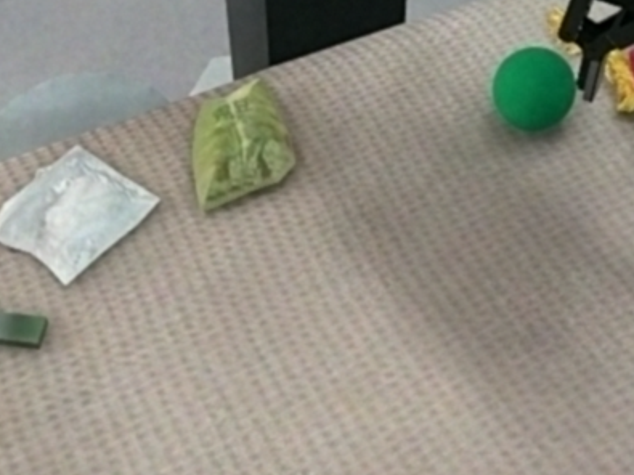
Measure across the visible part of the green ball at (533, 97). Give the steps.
Actual span ~ 6.3 cm
Endpoints: (533, 46), (533, 131)
Span in the image = 131 - 46 = 85 px
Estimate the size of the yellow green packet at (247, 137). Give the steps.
Actual span ~ 7.7 cm
Endpoints: (192, 160), (283, 123)
Span in the image = sqrt((283 - 192)**2 + (160 - 123)**2) = 98 px
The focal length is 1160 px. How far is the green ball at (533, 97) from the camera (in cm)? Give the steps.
Distance from the camera = focal length * actual span / span in the image = 1160 * 6.3 / 85 = 86.0 cm
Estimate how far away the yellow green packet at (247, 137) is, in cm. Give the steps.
Distance from the camera = focal length * actual span / span in the image = 1160 * 7.7 / 98 = 91.1 cm
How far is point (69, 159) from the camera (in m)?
0.871
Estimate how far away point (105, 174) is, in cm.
86.4
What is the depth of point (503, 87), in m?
0.870
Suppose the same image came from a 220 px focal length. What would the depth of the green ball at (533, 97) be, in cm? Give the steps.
Distance from the camera = focal length * actual span / span in the image = 220 * 6.3 / 85 = 16.3 cm
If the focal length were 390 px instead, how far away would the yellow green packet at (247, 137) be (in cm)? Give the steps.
Distance from the camera = focal length * actual span / span in the image = 390 * 7.7 / 98 = 30.6 cm
